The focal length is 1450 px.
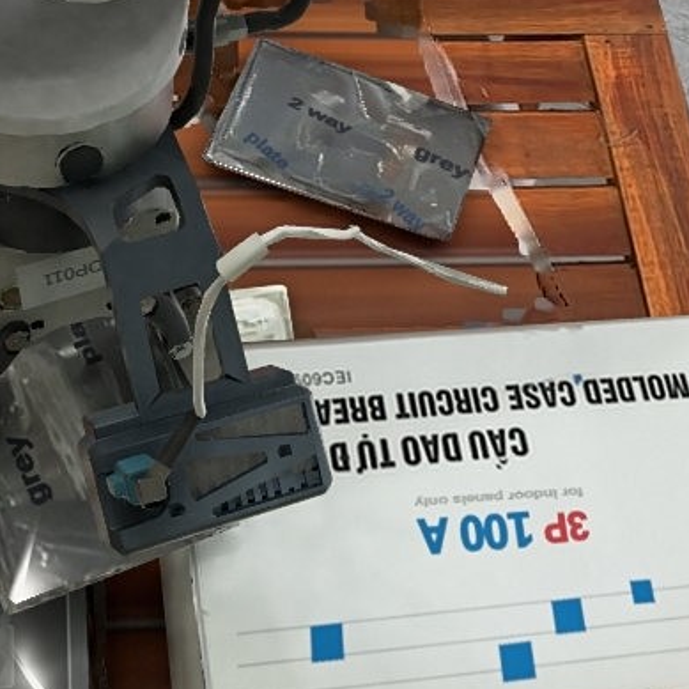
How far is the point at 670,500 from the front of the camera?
0.581 meters

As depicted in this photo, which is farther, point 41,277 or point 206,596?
point 206,596

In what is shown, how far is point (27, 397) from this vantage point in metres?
0.530

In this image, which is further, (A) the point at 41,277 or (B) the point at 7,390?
(B) the point at 7,390

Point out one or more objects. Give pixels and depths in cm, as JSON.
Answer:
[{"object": "white circuit breaker box", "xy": [650, 470], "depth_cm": 58.5}]

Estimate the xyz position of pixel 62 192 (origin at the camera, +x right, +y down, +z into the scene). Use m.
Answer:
(-0.078, -0.042, 0.397)

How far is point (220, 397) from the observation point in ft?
1.340

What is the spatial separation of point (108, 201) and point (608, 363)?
0.273 m

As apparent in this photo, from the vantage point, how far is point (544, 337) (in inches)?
23.73

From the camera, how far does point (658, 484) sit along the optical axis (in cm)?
58.3

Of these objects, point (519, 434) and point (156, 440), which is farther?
point (519, 434)

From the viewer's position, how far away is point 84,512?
516 mm

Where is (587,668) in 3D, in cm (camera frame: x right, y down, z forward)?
(9.0, 12.0, 54.5)

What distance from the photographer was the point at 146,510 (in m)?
0.399

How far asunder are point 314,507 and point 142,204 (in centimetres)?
15.8

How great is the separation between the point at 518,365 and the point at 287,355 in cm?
9.5

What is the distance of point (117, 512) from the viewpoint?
396mm

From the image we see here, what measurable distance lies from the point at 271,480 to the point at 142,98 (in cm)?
11.4
